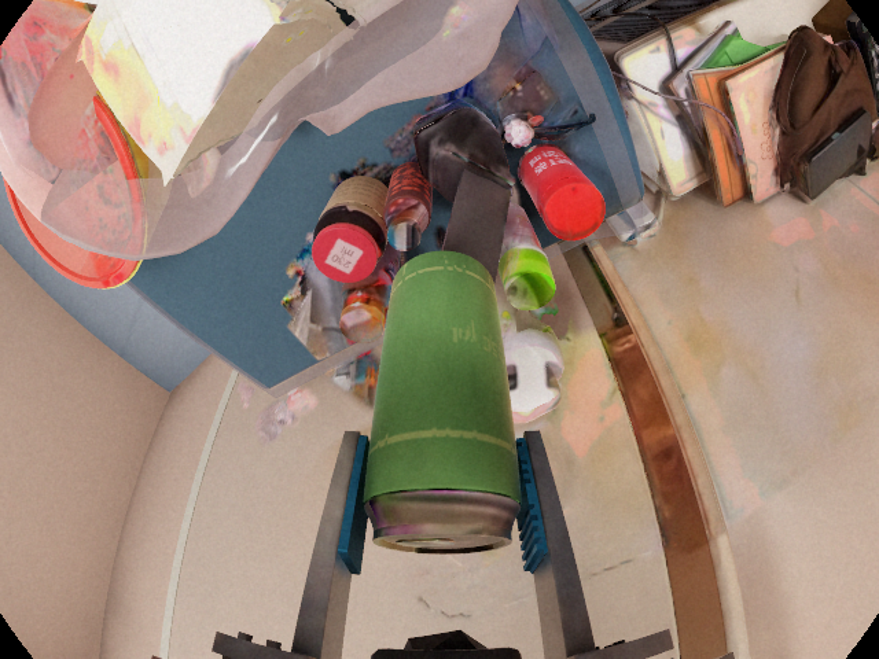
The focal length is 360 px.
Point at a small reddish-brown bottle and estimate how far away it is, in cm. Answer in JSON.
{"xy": [416, 202], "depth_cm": 24.3}
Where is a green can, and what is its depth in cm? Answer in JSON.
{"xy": [438, 479], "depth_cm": 9.4}
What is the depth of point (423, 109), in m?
0.26
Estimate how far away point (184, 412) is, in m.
1.34
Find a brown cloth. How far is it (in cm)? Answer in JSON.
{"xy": [794, 129], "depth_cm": 21.8}
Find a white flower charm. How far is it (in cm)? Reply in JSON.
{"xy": [519, 124], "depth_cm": 25.1}
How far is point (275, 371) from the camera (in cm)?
50.1
